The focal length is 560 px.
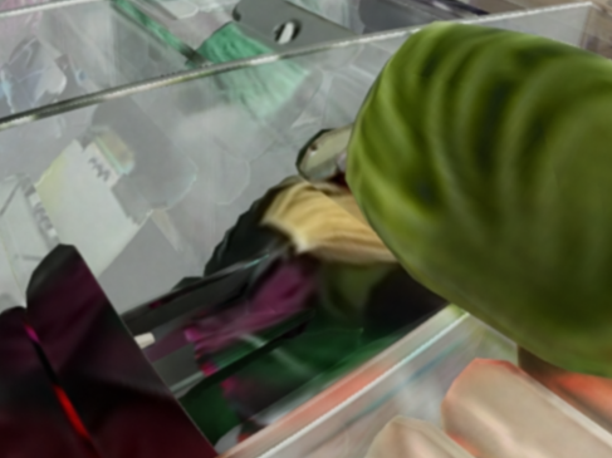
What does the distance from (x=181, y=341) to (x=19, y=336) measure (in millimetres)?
22

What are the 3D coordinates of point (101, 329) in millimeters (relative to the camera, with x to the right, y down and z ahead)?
(-20, 10, 51)

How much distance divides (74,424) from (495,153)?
0.141 ft

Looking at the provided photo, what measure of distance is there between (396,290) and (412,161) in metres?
0.040

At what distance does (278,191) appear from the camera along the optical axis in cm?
8.0

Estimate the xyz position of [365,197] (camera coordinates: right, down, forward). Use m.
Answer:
(0.003, -0.002, 0.031)

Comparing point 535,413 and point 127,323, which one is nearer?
point 535,413

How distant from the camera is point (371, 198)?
0.031m

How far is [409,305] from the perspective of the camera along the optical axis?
0.065 meters

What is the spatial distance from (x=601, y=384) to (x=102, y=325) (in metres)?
0.044

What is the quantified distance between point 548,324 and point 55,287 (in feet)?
0.162

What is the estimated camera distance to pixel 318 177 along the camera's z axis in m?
0.081

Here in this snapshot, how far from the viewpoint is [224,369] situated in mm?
67

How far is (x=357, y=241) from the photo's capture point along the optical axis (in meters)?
0.071

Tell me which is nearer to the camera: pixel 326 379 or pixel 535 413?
pixel 535 413

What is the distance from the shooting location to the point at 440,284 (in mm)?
31

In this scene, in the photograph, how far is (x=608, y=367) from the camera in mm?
23

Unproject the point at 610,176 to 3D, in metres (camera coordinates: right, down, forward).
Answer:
(0.012, -0.002, 0.020)

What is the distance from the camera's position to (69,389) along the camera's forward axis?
0.162ft

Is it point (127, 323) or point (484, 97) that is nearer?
point (484, 97)
